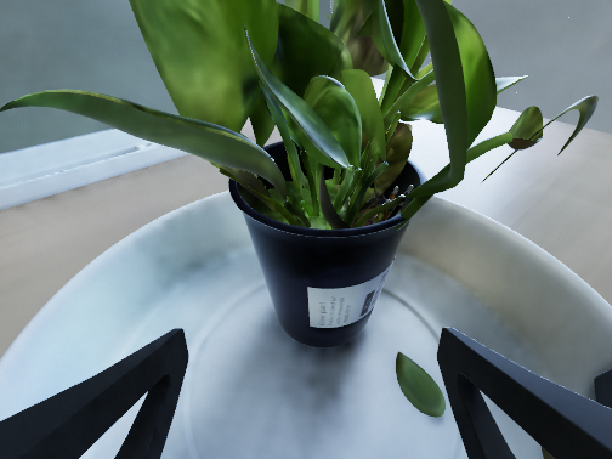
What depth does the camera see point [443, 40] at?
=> Around 65 mm.
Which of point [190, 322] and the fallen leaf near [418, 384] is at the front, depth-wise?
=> The fallen leaf near [418, 384] sits closer.
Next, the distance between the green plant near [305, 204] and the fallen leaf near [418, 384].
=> 116 mm or so.
